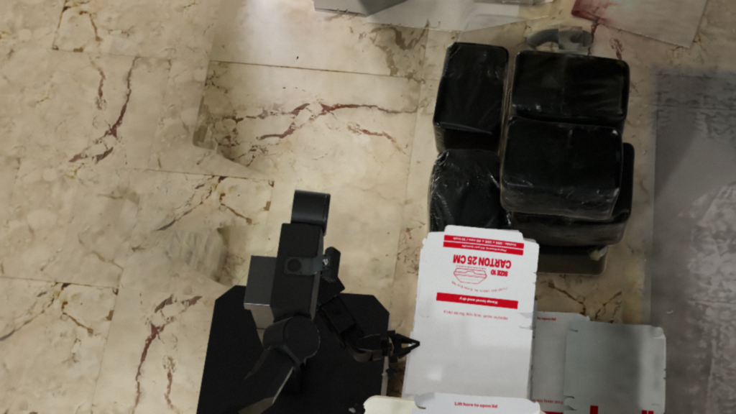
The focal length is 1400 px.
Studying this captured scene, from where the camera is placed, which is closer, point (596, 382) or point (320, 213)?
point (320, 213)

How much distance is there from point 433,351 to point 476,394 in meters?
0.193

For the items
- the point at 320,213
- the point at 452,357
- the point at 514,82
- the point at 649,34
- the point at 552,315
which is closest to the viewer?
the point at 320,213

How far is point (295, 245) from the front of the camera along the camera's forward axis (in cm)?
391.8

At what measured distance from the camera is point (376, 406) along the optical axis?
13.444ft

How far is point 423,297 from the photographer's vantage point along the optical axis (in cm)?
439.2

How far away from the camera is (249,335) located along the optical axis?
475.5cm

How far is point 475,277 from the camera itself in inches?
173.64

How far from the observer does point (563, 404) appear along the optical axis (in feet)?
15.842

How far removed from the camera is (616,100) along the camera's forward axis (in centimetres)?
461.7

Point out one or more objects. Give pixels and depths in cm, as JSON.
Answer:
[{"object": "small black wrapped pack", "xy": [466, 94], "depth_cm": 515.9}]

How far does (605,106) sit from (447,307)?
0.874 metres

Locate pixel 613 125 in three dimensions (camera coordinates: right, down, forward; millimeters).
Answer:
(816, -271, 4644)

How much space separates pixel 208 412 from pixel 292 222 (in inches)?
38.32

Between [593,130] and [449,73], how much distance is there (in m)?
0.831

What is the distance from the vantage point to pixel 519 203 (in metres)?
4.579

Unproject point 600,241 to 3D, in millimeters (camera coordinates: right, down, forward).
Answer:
(800, 117, 4805)

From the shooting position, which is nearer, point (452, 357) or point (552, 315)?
point (452, 357)
